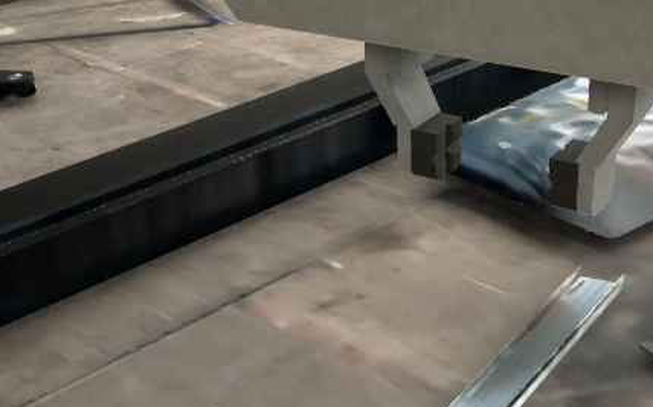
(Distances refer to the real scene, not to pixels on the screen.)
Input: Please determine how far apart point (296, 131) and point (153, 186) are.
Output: around 81 millimeters
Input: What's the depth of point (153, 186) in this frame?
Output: around 507 millimeters
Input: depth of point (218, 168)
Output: around 515 millimeters
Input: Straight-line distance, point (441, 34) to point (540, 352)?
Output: around 140 millimeters
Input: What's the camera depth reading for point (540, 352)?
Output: around 420 millimeters
